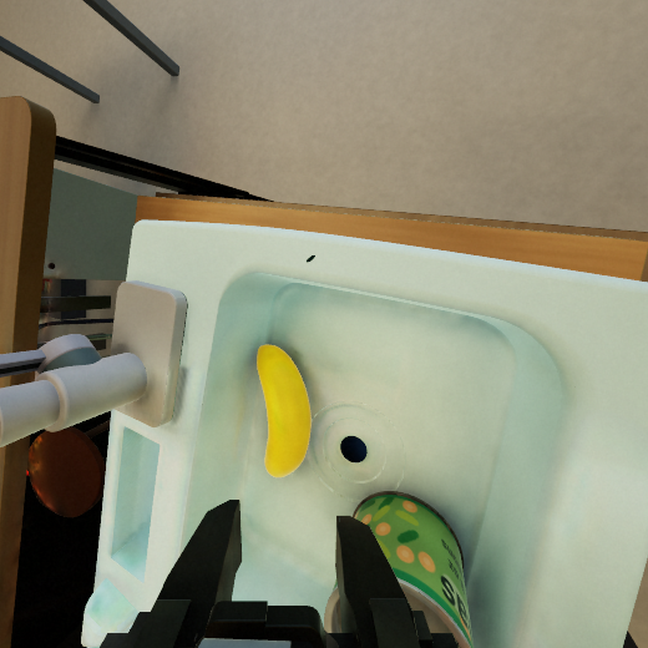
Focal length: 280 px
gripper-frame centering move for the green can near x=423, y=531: Right by 7.0 cm / down by 2.7 cm
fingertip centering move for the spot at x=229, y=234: Left by 3.3 cm / up by 13.1 cm
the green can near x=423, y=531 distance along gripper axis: 3.0 cm
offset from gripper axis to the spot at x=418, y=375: Right by 7.5 cm / up by 4.8 cm
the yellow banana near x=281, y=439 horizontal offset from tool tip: Left by 0.8 cm
